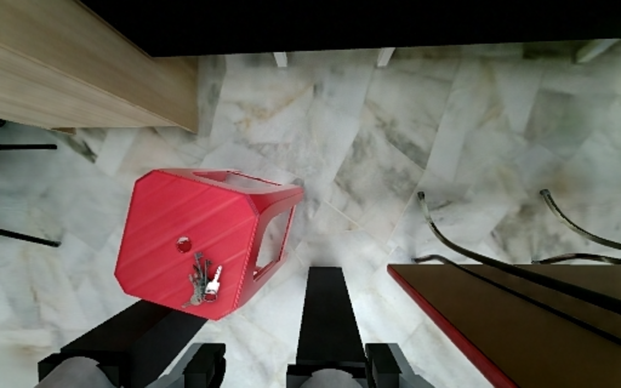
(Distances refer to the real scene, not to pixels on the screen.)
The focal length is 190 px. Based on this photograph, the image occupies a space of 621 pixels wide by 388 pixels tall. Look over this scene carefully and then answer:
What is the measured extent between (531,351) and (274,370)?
95.9 cm

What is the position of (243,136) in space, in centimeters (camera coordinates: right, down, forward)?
(-29.6, -25.3, 83.2)

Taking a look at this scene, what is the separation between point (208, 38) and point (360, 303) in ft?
3.559

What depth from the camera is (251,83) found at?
825 millimetres

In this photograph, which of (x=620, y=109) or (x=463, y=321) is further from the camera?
(x=620, y=109)

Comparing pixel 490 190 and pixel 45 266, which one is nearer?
pixel 490 190

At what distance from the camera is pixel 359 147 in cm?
80.7

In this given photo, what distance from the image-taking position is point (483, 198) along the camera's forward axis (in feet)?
2.575

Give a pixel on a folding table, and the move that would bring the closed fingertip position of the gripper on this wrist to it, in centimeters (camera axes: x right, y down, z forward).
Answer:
(534, 308), offset (38.9, 11.8, 23.1)

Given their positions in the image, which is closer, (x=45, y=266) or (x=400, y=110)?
(x=400, y=110)

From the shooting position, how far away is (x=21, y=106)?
1.887 ft

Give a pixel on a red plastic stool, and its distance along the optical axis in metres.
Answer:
(159, 209), 0.393 metres

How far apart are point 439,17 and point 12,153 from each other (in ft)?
5.873

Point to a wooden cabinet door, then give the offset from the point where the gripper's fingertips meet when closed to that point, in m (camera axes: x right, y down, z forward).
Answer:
(21, 81), offset (-0.675, -0.342, 0.354)

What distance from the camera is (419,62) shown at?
2.580ft

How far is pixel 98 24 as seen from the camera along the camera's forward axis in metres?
0.469

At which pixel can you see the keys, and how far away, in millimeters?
(205,281), 374 millimeters

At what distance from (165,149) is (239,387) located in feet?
3.690

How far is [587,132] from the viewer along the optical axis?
0.758 m

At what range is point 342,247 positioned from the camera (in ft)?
2.690

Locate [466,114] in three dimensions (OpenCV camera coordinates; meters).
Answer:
(0.643, -0.328, 0.781)
